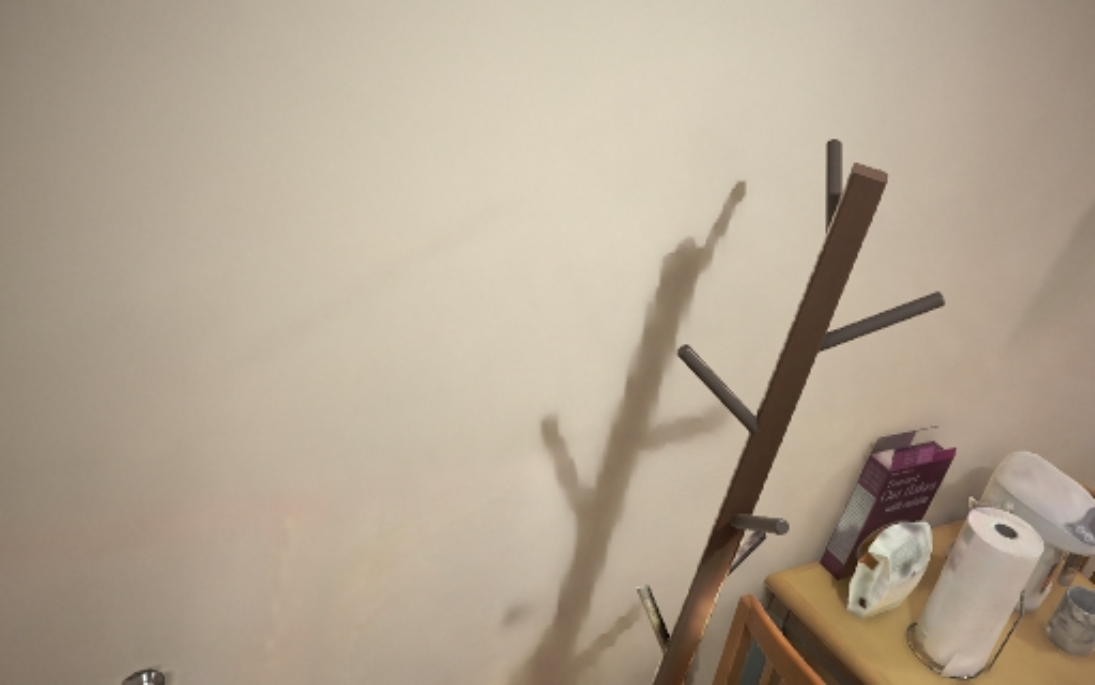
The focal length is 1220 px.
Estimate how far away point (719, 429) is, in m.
2.07
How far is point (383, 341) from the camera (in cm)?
156.4
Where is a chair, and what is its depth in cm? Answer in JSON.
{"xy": [747, 626], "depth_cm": 218.8}
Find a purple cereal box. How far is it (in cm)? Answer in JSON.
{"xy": [890, 467], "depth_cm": 234.2}
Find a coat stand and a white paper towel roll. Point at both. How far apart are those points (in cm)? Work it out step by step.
Coat stand: at (764, 442), depth: about 161.6 cm
White paper towel roll: at (961, 632), depth: about 225.1 cm
Offset in the image plane: about 62.2 cm
Depth offset = 225.1 - 161.6 = 63.5 cm
Straight-line distance = sqrt(offset in the image plane^2 + depth offset^2) = sqrt(62.2^2 + 63.5^2) = 88.9 cm
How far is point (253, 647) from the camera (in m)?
1.74
